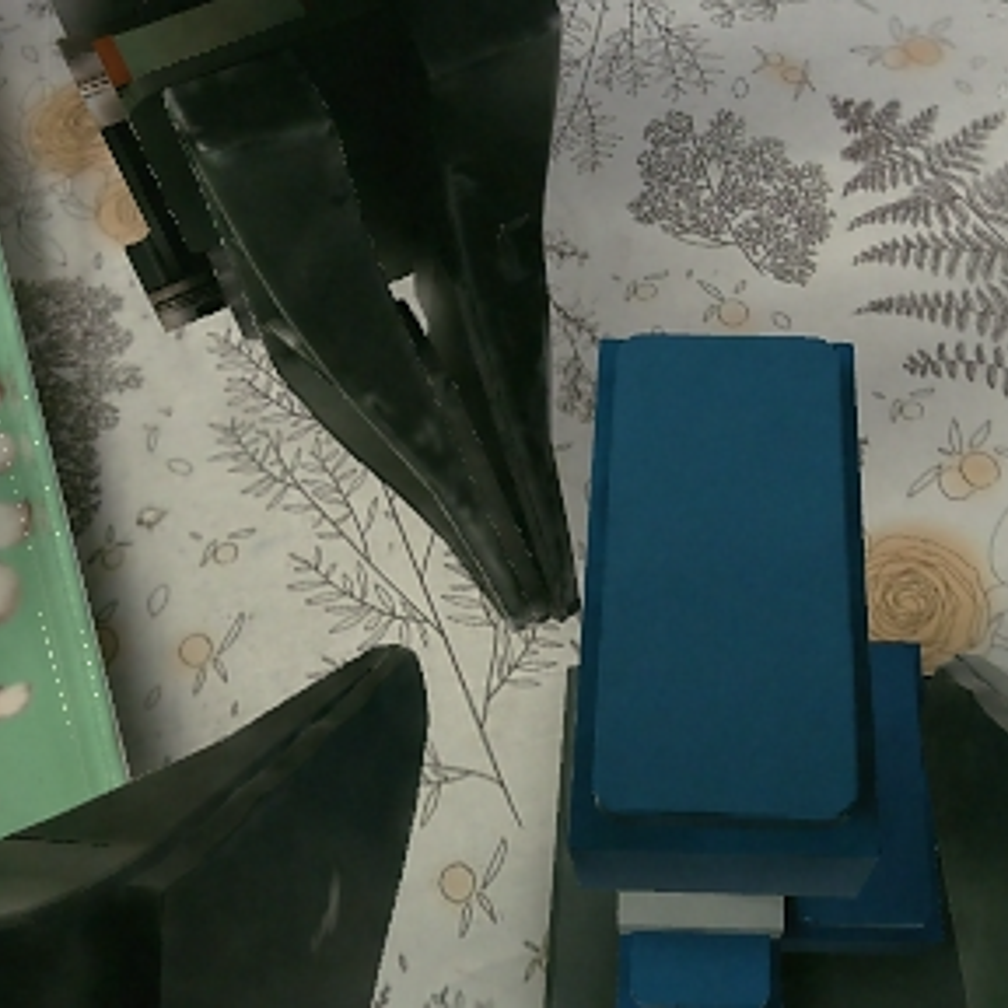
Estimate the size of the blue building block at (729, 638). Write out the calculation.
Physical size: about 6.4 cm
Edges: (723, 892), (738, 336)
Size in the image = sqrt((738 - 723)^2 + (892 - 336)^2) = 556 px
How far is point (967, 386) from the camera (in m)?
0.354
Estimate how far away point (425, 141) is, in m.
0.203
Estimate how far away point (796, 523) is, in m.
0.145
